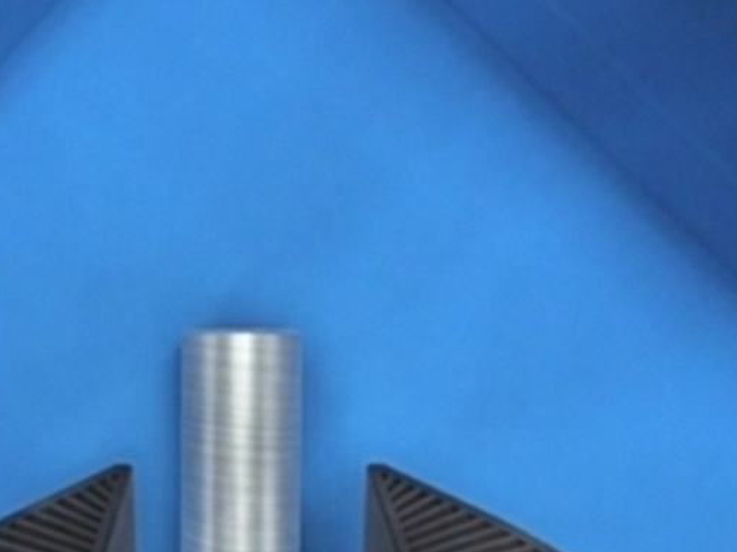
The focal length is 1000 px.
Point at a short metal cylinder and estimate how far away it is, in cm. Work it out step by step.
Position in the image: (255, 449)
Edges: (181, 515), (299, 515)
Size in pixels = 299 - 181 = 118 px
Actual size ≈ 2.3 cm
Depth = focal length * actual size / size in pixels = 1000 * 2.3 / 118 = 19.5 cm
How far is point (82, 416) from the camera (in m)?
0.216
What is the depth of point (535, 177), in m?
0.213
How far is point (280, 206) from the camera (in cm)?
21.4
